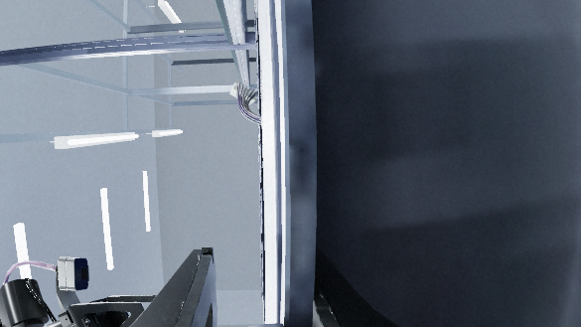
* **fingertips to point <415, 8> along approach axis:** 39 mm
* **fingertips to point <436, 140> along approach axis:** 21 mm
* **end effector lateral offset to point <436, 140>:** right 53 mm
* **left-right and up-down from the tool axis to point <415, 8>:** right 47 mm, up 59 mm
